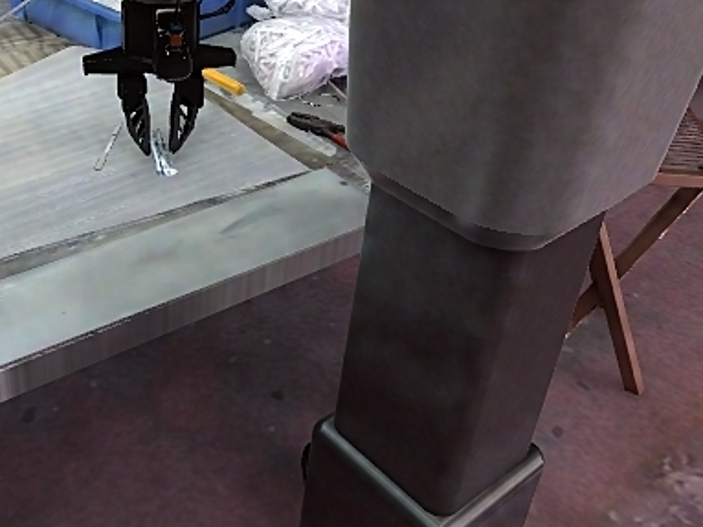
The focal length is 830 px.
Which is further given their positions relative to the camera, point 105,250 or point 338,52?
point 338,52

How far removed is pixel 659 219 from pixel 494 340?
105.9cm

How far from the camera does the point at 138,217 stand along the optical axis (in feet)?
2.427

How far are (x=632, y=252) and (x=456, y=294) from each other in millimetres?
1082

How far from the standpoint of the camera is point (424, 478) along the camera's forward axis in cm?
53.7

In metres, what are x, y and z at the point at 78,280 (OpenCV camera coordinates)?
(-0.224, 0.014, 0.656)

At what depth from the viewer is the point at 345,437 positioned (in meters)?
0.582

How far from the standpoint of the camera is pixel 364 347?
1.751 feet

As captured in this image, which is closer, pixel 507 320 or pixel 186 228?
pixel 507 320

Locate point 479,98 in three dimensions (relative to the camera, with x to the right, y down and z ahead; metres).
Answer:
(0.054, -0.072, 0.366)

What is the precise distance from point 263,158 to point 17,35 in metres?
0.460

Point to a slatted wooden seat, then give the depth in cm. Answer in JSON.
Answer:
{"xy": [599, 294], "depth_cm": 151.3}

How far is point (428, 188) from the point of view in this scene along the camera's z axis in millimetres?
412

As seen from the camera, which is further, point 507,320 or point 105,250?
point 105,250

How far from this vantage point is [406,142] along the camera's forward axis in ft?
1.341

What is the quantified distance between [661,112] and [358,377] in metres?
0.242

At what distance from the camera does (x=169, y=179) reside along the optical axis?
2.625 feet

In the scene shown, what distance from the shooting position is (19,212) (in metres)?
0.721
